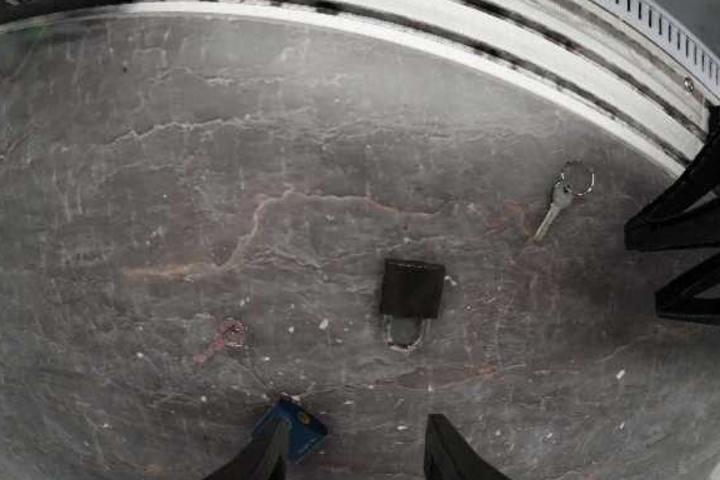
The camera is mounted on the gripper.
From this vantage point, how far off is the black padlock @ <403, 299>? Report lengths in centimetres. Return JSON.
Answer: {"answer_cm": 18.4}
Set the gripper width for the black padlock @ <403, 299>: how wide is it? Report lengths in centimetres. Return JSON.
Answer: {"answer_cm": 3.1}
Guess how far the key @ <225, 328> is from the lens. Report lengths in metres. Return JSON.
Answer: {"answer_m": 0.198}
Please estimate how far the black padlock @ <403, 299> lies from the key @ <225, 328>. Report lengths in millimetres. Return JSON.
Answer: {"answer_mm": 104}
